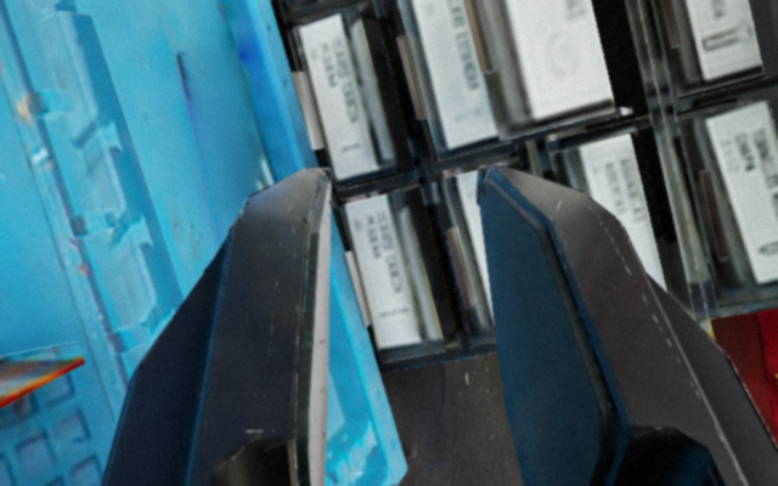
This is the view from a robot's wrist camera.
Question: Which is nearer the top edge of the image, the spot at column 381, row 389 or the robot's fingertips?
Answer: The robot's fingertips.

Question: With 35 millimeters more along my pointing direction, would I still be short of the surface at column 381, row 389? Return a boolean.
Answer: True

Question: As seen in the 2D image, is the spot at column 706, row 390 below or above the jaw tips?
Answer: Below.

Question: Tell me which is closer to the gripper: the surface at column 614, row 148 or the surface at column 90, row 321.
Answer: The surface at column 90, row 321.

